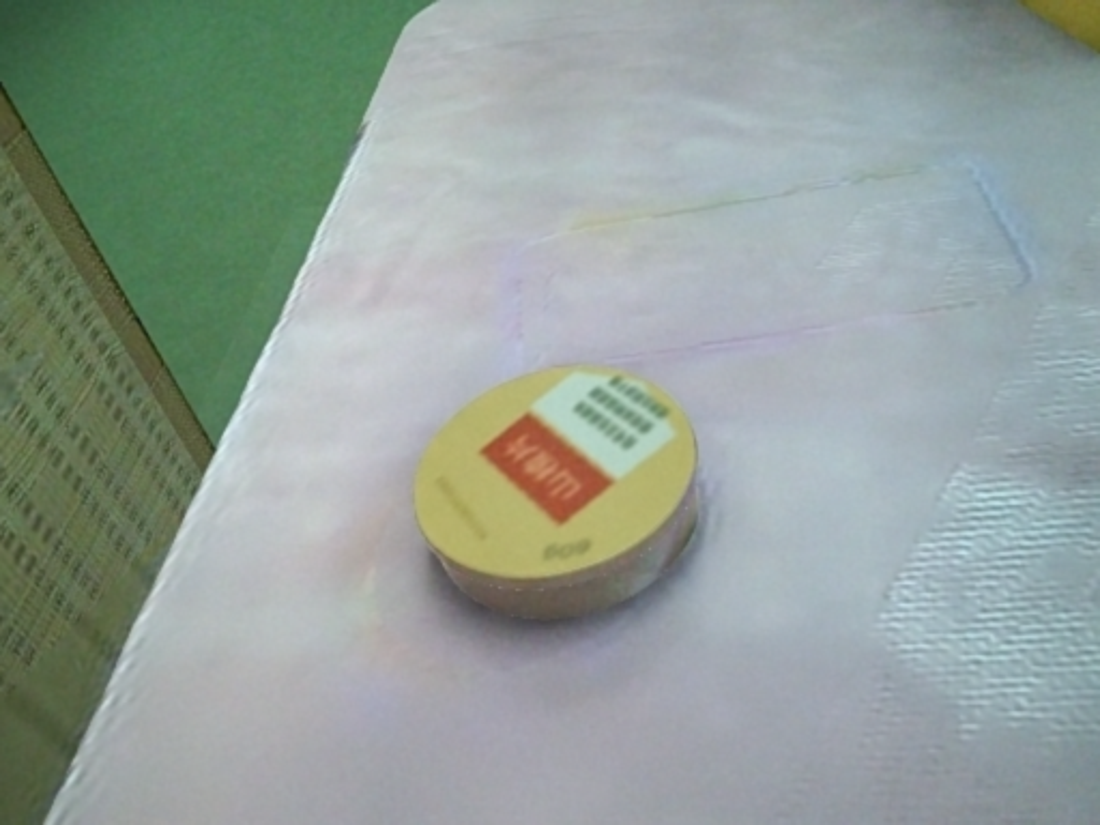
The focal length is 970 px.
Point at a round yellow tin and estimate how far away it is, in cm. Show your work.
Location: (568, 495)
Edges: (412, 491), (698, 491)
Apparent span = 698 - 412 = 286 px
True span ≈ 7.9 cm
Distance = focal length · true span / apparent span = 970 · 7.9 / 286 = 26.8 cm
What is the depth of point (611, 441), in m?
0.27
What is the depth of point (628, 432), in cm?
27.2
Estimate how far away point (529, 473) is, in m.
0.27
